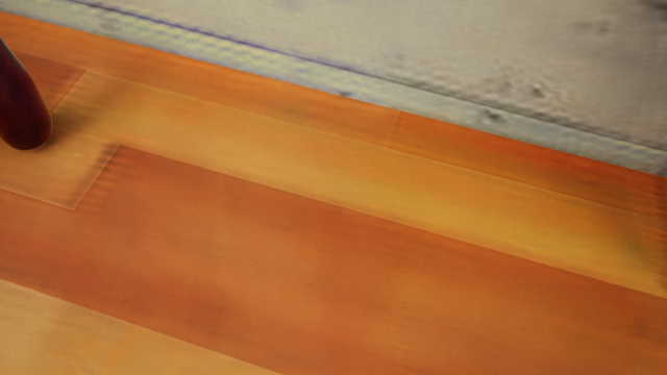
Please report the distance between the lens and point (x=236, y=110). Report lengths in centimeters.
24.4
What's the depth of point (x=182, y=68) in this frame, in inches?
10.2
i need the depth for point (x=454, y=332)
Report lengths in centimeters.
19.2
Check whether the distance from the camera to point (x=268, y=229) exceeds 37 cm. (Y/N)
N
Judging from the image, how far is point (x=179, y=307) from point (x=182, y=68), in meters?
0.104
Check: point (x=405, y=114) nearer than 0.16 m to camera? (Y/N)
N
